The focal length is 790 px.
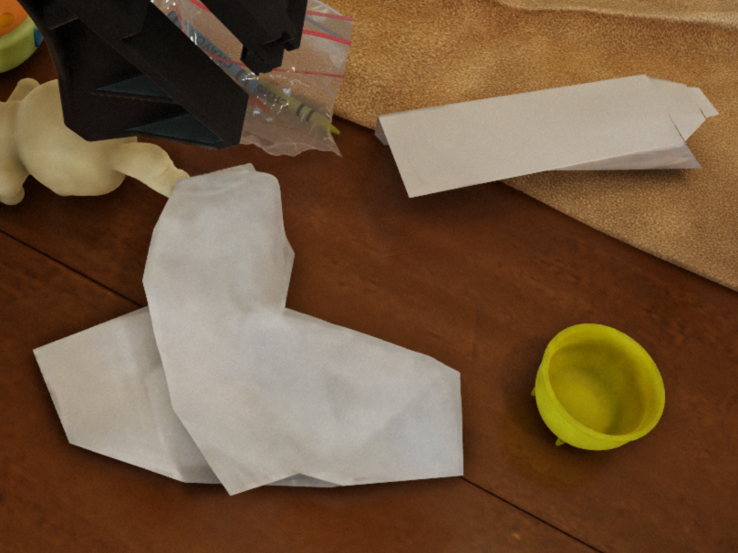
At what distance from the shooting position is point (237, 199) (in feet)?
1.179

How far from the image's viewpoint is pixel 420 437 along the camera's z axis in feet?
1.146

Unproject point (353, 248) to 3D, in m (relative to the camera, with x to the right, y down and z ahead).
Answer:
(-0.008, -0.015, 0.422)

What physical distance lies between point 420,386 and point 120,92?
0.173 metres

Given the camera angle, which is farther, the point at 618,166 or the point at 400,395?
the point at 618,166

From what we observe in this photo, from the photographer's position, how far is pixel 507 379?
39.3cm

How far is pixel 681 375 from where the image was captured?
0.411 meters

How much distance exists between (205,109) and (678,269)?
312 millimetres

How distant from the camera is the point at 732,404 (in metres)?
0.406

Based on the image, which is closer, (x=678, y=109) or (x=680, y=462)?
(x=680, y=462)

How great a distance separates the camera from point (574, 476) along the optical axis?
1.213 ft

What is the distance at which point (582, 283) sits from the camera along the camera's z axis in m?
0.434

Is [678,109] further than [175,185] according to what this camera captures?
Yes

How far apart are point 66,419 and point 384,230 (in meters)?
0.186

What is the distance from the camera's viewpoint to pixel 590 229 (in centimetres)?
45.7

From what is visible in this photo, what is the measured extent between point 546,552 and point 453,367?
9.6 cm

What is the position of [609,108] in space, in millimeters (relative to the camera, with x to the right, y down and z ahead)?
(138, -96, 446)
